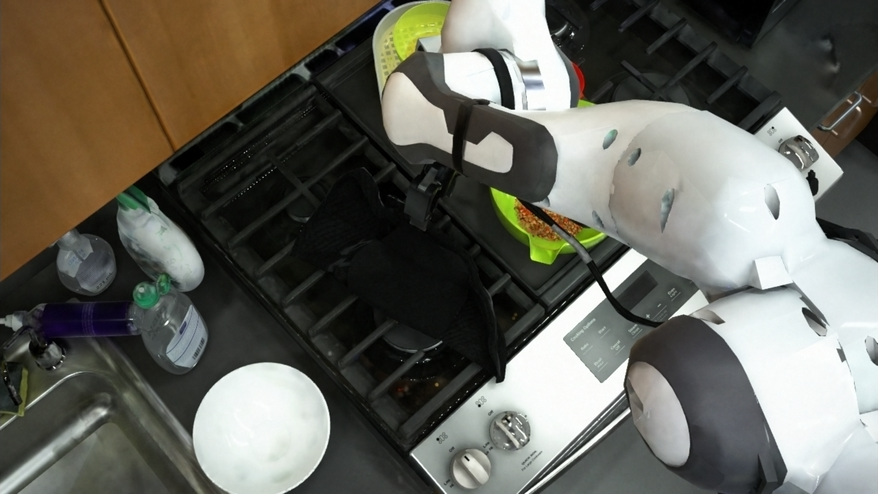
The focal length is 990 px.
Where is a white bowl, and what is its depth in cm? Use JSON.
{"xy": [239, 429], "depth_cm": 131.8}
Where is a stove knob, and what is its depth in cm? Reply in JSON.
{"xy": [507, 427], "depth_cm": 123.8}
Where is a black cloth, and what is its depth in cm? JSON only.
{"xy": [446, 280], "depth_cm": 129.0}
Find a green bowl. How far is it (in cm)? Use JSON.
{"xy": [505, 215], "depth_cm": 126.8}
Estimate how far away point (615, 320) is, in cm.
133.5
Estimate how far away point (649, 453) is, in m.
2.191
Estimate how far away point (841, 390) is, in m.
0.580
